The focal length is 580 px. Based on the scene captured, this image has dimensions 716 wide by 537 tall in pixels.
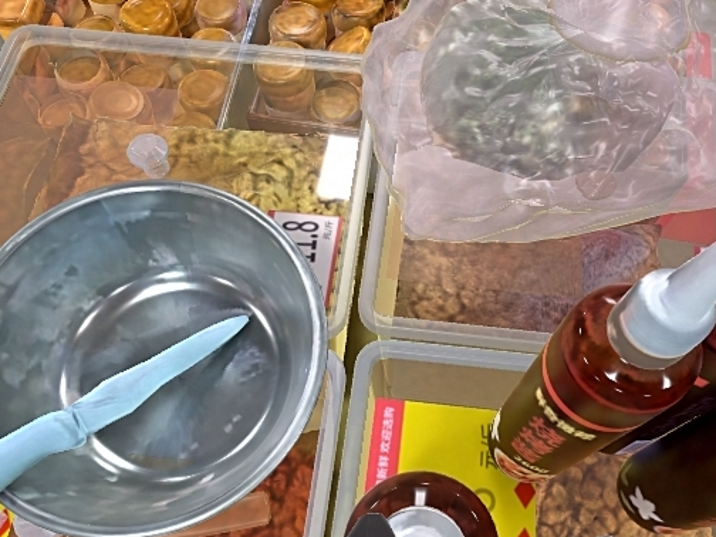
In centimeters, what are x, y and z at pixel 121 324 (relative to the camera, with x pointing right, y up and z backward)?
(-14.7, -4.0, -37.2)

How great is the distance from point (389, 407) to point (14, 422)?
205mm

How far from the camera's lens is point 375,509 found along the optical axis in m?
0.167

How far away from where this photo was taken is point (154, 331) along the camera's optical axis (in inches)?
14.50

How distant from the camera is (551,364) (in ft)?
0.705

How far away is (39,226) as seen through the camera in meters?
0.334

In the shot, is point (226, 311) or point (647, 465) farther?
point (226, 311)

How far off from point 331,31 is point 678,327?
59.7 cm

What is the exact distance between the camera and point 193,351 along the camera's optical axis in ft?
1.098

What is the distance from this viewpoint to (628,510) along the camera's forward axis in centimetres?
29.6

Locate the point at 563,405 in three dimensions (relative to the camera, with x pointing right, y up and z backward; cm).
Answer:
(8.0, -5.4, -21.4)

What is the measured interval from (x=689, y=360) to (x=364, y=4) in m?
0.563

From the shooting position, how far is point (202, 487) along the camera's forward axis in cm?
30.1

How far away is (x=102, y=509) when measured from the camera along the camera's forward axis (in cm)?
28.0

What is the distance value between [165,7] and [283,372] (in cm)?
49.2
